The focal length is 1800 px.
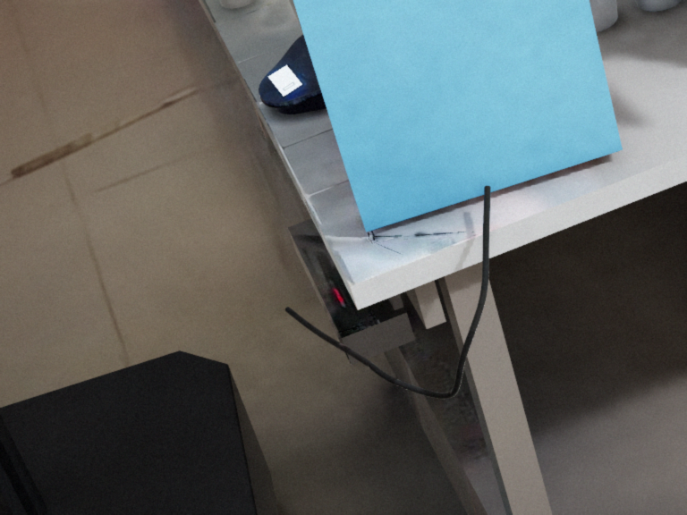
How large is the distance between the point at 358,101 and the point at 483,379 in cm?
33.3

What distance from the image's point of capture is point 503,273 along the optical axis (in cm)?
254.9

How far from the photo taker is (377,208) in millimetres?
1641

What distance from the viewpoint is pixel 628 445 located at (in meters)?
2.216

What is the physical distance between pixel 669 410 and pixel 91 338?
1100 mm

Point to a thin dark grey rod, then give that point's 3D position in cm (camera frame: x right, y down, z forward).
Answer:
[486,200], at (12.8, -5.1, 160.6)

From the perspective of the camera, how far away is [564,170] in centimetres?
166.5

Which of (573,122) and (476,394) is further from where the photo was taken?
(476,394)

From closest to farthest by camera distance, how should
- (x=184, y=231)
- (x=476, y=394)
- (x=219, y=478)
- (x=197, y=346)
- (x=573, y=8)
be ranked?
(x=573, y=8) → (x=476, y=394) → (x=219, y=478) → (x=197, y=346) → (x=184, y=231)

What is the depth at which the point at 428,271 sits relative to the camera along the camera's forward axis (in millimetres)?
1625

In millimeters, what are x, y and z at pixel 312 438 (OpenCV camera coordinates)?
(-45, 266, 2636)

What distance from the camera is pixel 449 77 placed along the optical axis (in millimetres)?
1568

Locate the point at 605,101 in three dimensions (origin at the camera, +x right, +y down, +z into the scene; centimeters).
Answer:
(23.4, -14.0, 161.0)

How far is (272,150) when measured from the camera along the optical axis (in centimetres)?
328.5

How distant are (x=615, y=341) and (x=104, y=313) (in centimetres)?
99.8

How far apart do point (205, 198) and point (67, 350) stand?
0.418 m

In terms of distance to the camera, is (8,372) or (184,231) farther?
(184,231)

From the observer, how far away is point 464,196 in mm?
1647
